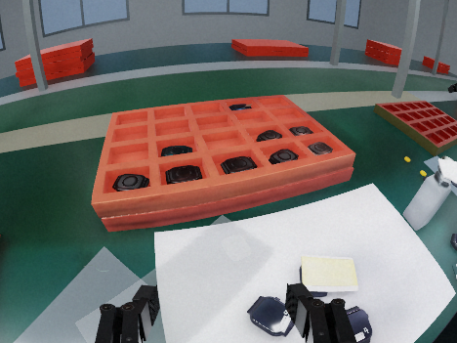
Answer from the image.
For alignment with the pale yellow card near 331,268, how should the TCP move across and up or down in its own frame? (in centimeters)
right by 14.8 centimeters, then down by 6.5 centimeters
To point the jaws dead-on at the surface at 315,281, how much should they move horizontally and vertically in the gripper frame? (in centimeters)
right by 11.9 centimeters, then down by 7.3 centimeters
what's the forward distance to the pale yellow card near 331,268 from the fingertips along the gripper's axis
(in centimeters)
14.0 centimeters
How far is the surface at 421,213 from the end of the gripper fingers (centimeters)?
39.2 centimeters
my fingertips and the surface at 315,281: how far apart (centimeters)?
18.7 centimeters
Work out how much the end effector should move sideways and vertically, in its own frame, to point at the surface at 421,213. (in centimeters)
right by 35.4 centimeters, then down by 2.3 centimeters
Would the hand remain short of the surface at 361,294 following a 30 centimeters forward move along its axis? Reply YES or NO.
NO
